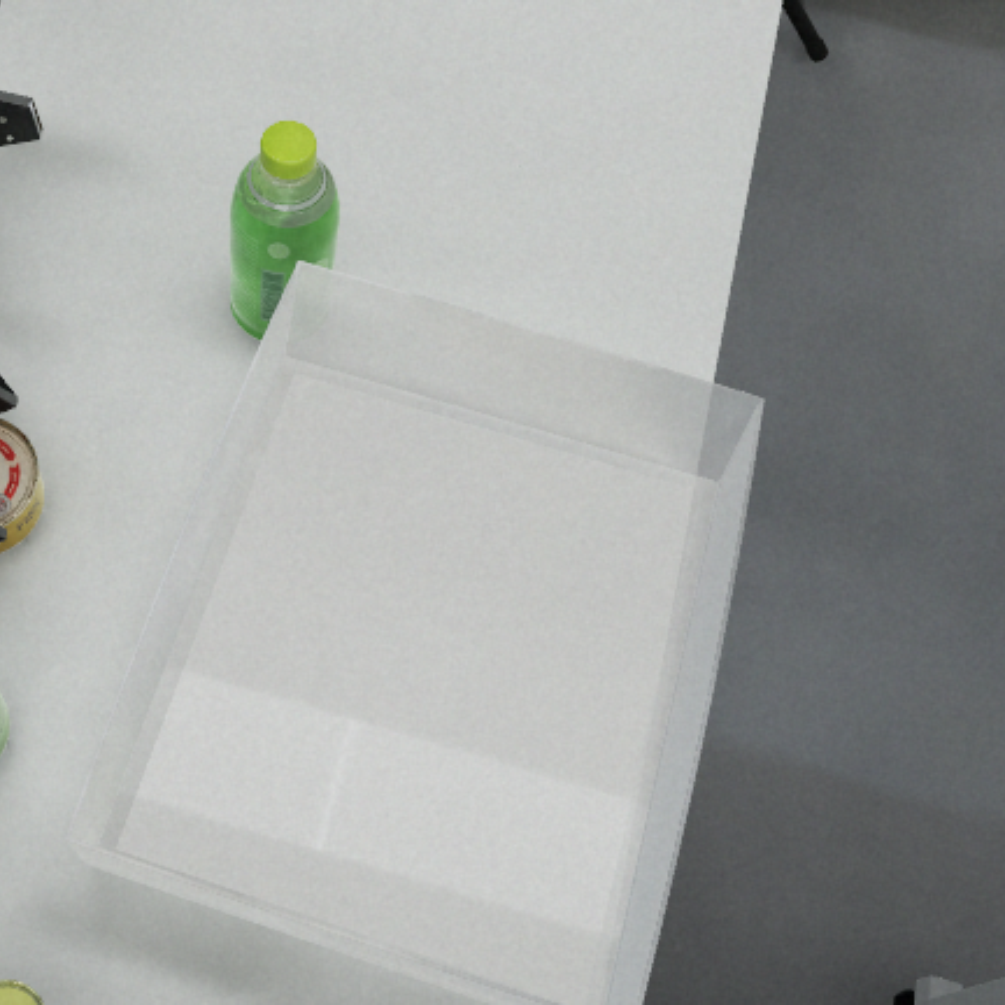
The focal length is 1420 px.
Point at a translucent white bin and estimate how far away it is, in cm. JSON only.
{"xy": [405, 729], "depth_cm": 75.5}
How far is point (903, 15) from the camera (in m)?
2.062
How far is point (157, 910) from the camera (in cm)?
71.3
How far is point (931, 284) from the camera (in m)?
1.855
